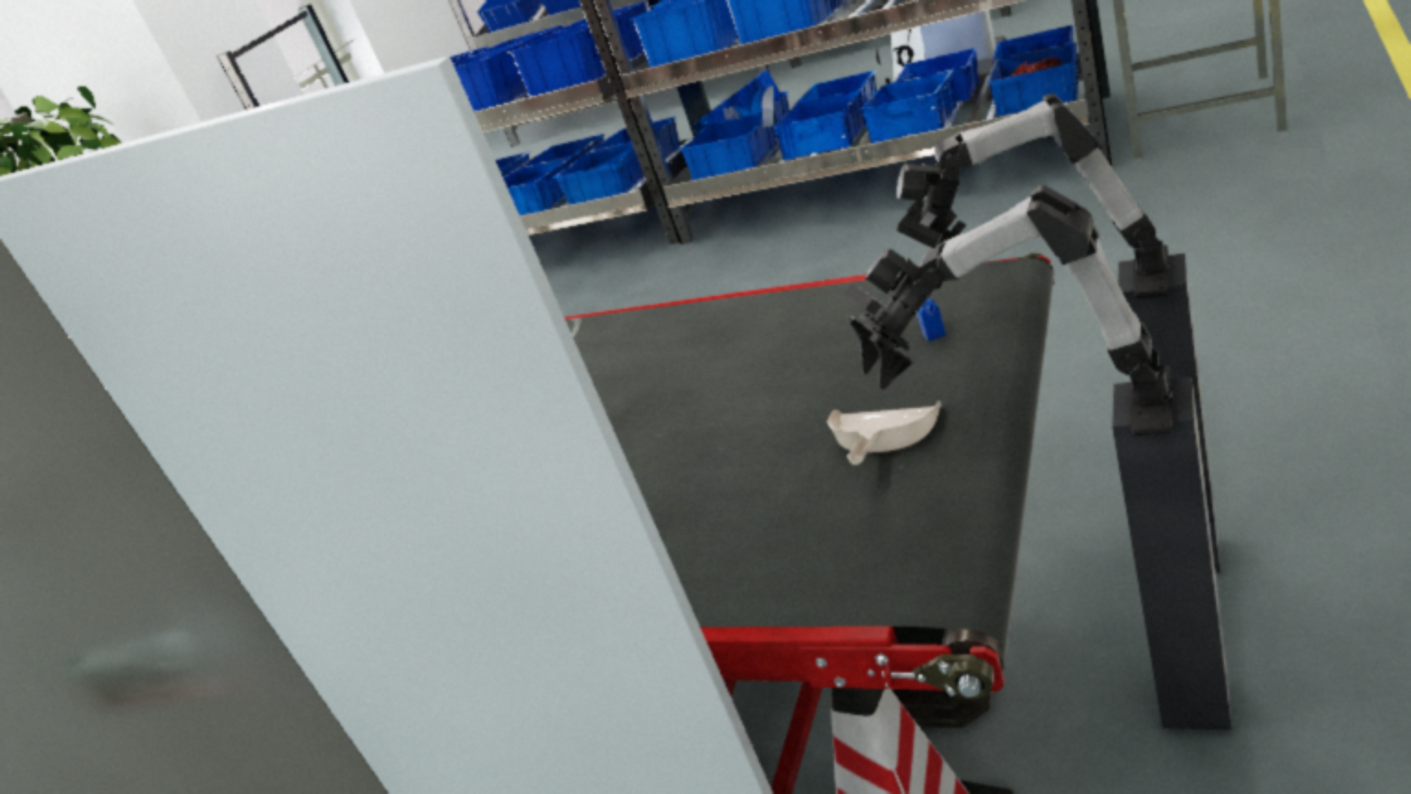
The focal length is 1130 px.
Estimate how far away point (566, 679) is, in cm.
208.6
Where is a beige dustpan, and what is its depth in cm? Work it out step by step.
Position in the image: (879, 434)
Endpoints: (836, 438), (931, 429)
Size in pixels = √((931 - 836)² + (438 - 429)²) = 95 px
True size ≈ 19.5 cm
Distance = focal length × true size / size in pixels = 1130 × 19.5 / 95 = 231.9 cm
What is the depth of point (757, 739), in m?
2.852
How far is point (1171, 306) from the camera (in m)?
2.449
